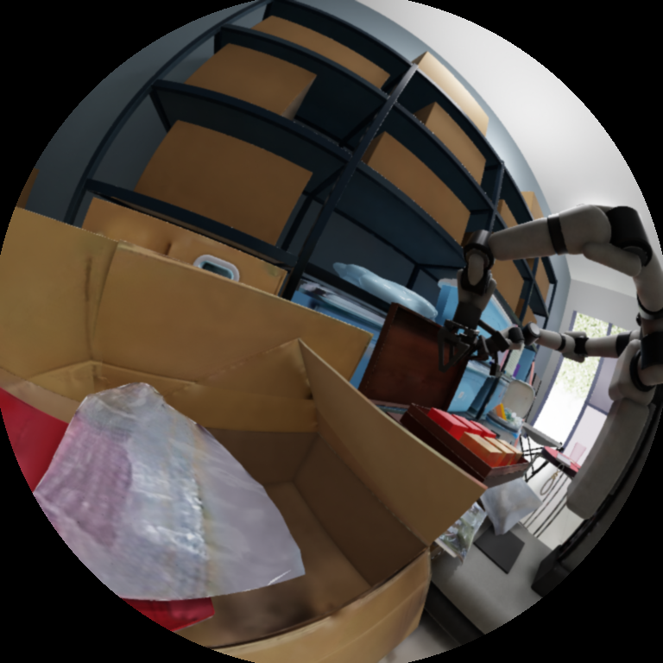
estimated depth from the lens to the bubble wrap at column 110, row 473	14 centimetres
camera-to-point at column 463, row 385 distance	100 centimetres
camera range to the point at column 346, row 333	53 centimetres
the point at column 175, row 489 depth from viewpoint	19 centimetres
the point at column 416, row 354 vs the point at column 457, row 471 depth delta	47 centimetres
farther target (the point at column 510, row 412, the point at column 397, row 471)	the point at column 510, row 412
